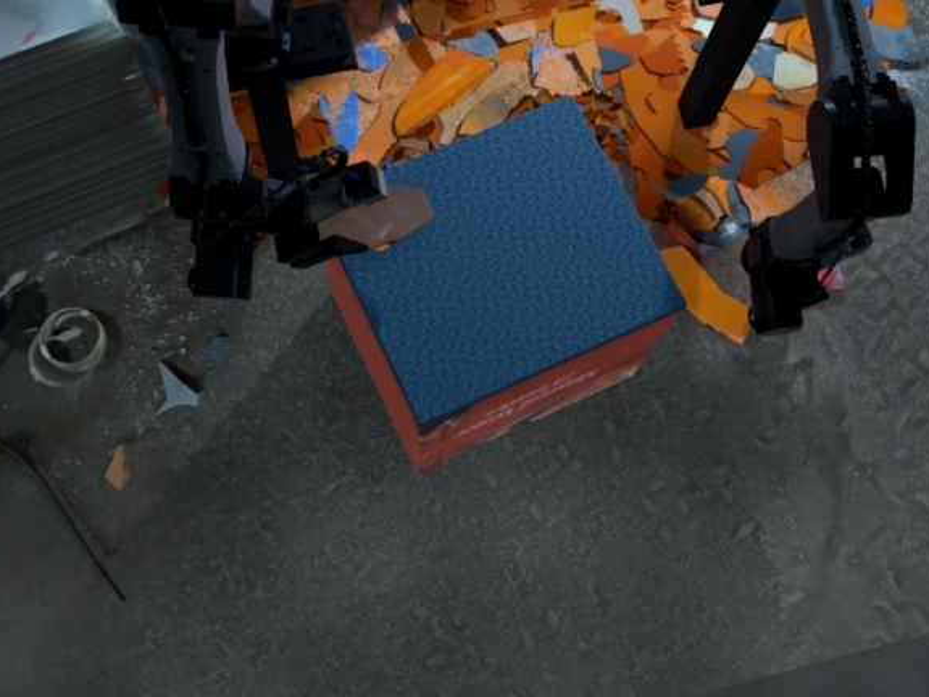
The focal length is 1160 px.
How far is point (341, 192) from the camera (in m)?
1.160
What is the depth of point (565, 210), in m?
1.375
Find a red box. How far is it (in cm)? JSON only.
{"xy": [454, 376], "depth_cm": 130.7}
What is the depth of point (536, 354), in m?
1.321
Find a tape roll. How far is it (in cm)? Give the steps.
Pixel: (81, 313)
Edge pixels: (49, 316), (96, 363)
Size in the image = √((96 − 49)² + (363 − 316)²) = 66 px
Real size ≈ 9.2 cm
Depth = focal length × real size / size in the image = 1160 × 9.2 / 66 = 161.7 cm
